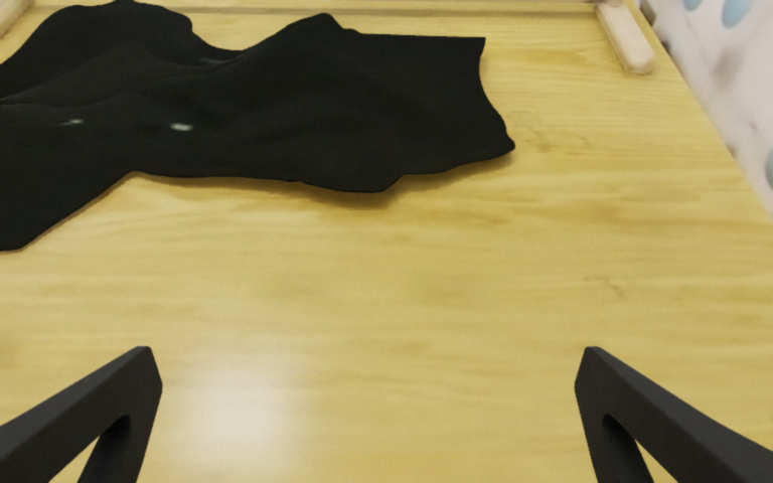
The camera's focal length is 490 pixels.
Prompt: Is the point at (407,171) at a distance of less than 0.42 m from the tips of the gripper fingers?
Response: Yes.

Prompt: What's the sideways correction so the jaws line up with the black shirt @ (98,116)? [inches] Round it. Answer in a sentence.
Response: Taken left-right from the claw, the black shirt @ (98,116) is located 8 in to the left.

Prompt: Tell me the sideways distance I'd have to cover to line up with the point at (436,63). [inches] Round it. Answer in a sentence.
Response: Centering the tool tip on the point at (436,63) calls for a sideways translation of 2 in to the right.

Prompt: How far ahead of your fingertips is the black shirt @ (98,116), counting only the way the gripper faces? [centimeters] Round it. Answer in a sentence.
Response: Measured along the approach axis, the fingertips are short of the black shirt @ (98,116) by 25 cm.

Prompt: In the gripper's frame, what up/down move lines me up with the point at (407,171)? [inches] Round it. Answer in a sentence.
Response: The up/down move of the end effector in its own frame that lines it up with the point at (407,171) is 2 in down.

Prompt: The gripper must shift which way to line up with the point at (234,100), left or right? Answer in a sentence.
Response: Relative to the end effector, the point at (234,100) falls on the left.

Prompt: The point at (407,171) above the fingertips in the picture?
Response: Yes.

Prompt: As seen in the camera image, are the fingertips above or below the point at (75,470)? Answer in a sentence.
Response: The fingertips appear above the point at (75,470) in the camera image.

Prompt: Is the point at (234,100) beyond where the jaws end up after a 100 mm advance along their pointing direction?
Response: Yes.

